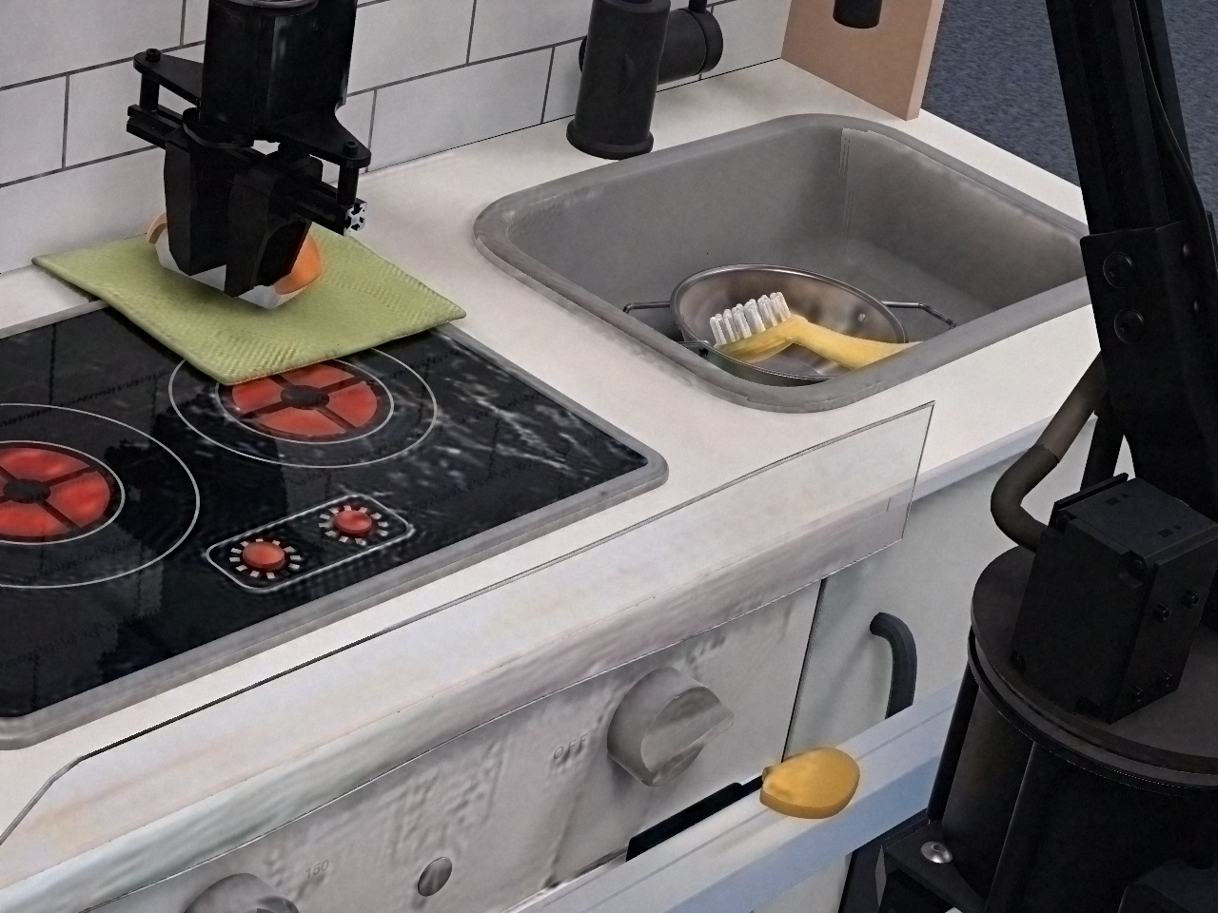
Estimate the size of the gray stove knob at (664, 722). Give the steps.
Actual size: about 3.8 cm
Edges: (621, 766), (703, 684)
Size in pixels = sqrt((703 - 621)^2 + (766 - 684)^2) = 116 px
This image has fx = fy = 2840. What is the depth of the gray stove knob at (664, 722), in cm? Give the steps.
Depth = focal length * actual size / size in pixels = 2840 * 3.8 / 116 = 93.0 cm
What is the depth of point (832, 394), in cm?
102.5
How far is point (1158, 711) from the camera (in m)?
0.695
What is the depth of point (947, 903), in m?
0.744
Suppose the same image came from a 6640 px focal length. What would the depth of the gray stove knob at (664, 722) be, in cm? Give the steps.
Depth = focal length * actual size / size in pixels = 6640 * 3.8 / 116 = 217.5 cm
